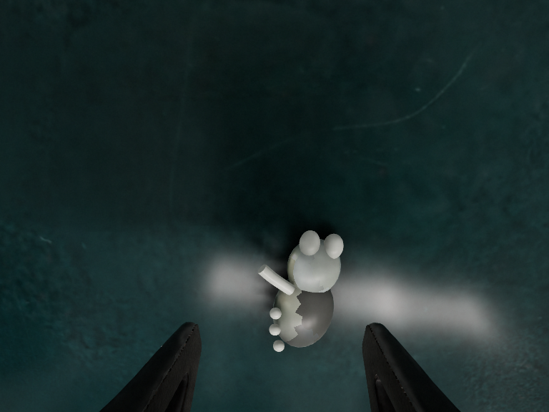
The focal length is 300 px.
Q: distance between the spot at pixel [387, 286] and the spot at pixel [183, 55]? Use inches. 5.3 inches
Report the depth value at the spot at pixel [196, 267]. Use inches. 5.7 inches
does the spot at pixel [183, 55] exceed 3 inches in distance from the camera yes
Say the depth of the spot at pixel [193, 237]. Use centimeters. 14.1 centimeters
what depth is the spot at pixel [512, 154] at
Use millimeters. 125 millimeters
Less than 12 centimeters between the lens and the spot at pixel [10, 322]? no
